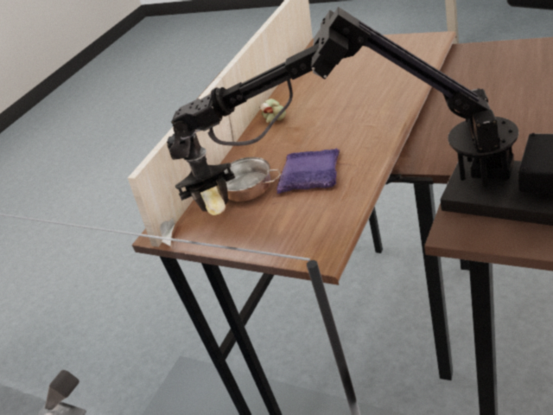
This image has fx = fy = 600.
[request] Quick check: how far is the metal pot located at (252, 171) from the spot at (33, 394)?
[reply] Just about 1.18 m.
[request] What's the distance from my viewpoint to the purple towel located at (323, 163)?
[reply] That's 1.10 m.
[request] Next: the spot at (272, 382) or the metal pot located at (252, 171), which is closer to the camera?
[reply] the metal pot located at (252, 171)
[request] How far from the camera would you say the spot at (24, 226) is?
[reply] It's roughly 2.60 m from the lens.
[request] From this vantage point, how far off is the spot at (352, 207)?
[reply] It's about 1.01 m away.
